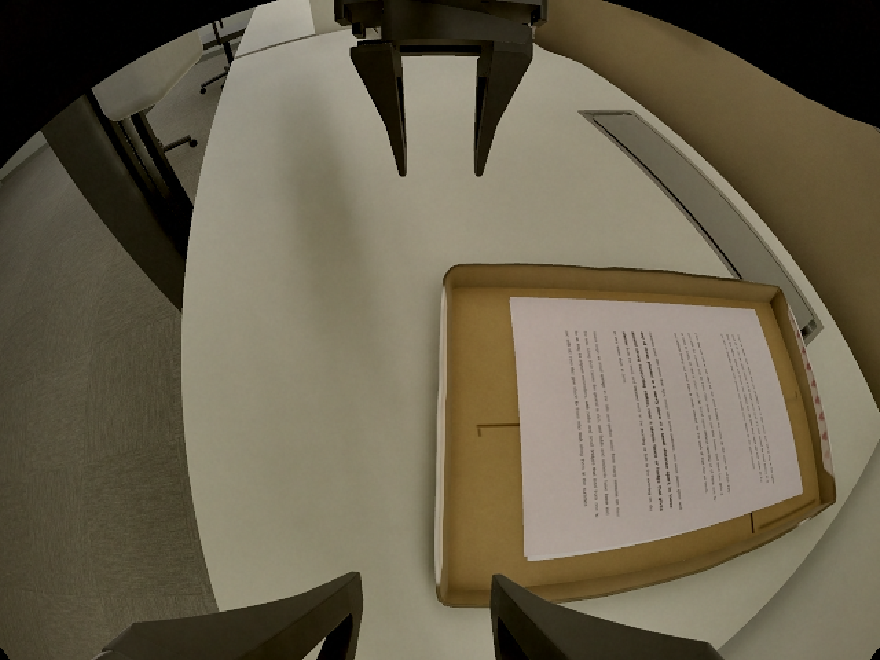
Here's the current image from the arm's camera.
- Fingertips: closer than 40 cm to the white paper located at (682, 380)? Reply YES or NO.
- YES
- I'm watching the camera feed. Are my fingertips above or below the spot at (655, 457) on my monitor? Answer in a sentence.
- In the picture, the fingertips are below the spot at (655, 457).
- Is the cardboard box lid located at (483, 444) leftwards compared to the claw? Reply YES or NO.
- NO
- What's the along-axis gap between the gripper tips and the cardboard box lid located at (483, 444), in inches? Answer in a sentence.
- In the pointing direction, the distance still to close between the jaws and the cardboard box lid located at (483, 444) is 6.5 in.
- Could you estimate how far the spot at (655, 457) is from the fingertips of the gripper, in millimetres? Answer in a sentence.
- The spot at (655, 457) sits 234 mm from the gripper's fingertips.
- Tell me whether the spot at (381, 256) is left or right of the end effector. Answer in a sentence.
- In the photo, the spot at (381, 256) is found to the left of the gripper.
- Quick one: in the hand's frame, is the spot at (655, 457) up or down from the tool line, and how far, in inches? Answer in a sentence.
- The gripper's vertical error to the spot at (655, 457), expressed in its own frame, is 0.5 in down.
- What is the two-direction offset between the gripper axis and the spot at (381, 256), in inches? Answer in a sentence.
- In the gripper frame, pointing the fingers straight at the spot at (381, 256) calls for a shift of 2.1 in left and 6.4 in up.
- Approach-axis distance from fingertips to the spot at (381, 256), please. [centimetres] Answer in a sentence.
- Ignoring sideways offset, the spot at (381, 256) is ahead of the fingertips along the gripper's axis by 25.5 cm.
